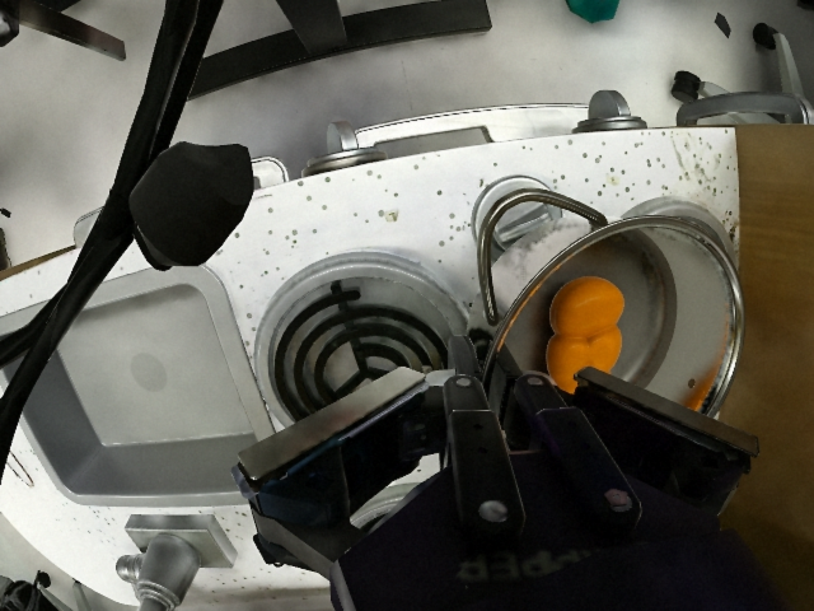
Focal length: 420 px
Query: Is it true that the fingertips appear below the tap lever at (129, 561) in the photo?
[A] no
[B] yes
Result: A
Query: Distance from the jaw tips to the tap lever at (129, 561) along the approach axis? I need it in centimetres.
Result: 1.4 centimetres
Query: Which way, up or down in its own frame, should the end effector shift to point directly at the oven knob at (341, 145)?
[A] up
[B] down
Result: A
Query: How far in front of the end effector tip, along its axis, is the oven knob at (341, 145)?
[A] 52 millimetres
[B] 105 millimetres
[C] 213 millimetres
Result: B
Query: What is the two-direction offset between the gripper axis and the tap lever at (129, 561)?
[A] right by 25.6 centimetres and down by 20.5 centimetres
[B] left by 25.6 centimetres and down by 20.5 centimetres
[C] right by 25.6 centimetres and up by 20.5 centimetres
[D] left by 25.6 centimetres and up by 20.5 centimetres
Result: B
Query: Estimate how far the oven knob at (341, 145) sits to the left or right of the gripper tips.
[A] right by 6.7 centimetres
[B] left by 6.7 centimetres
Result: B
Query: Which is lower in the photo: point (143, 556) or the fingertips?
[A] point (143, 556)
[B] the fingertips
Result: A
